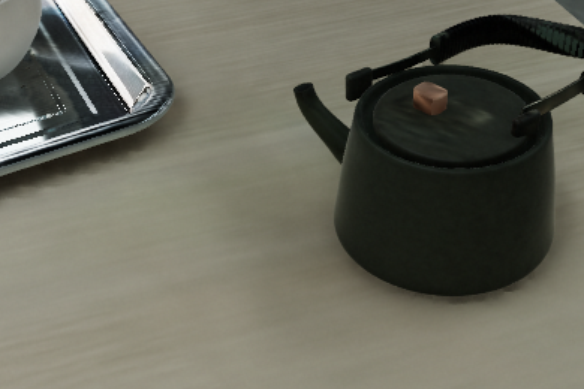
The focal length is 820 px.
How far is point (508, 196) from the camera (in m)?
0.310
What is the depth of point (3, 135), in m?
0.436
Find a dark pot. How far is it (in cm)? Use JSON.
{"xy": [391, 217], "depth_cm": 32.1}
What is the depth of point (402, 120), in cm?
32.8
